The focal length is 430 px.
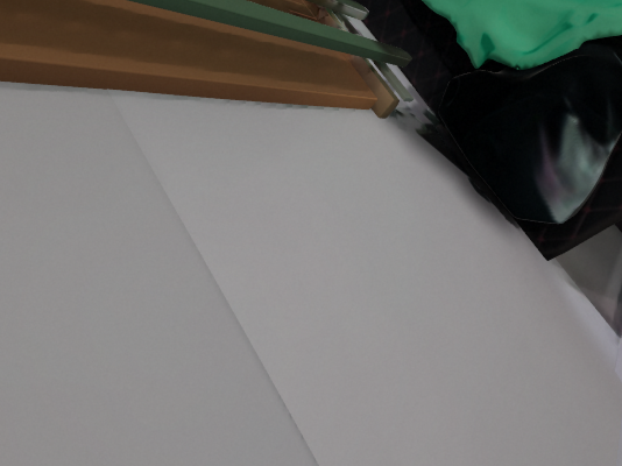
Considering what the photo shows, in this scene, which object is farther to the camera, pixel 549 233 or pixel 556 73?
pixel 549 233

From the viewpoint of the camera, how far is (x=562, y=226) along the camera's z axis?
2.032 ft

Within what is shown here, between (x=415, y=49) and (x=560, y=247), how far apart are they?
415 millimetres

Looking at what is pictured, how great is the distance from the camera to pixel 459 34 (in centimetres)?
61.7

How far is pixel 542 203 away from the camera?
0.579 metres

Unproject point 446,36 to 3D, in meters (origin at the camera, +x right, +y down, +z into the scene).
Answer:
(0.230, -0.332, 0.680)

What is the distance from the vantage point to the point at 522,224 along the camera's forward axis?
65.9 centimetres

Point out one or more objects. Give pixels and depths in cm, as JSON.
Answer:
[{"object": "black cloth", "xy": [548, 127], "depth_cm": 52.5}]

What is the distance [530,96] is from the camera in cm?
52.2

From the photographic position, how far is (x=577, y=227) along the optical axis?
0.606 metres

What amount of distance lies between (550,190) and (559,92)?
136 mm

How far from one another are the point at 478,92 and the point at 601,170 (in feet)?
0.652

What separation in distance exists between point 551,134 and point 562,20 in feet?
0.497

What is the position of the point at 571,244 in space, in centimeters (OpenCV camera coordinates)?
(40.2, 1.6, 61.6)

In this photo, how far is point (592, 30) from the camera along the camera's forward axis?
49.1 centimetres

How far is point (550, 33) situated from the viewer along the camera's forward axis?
0.531 meters
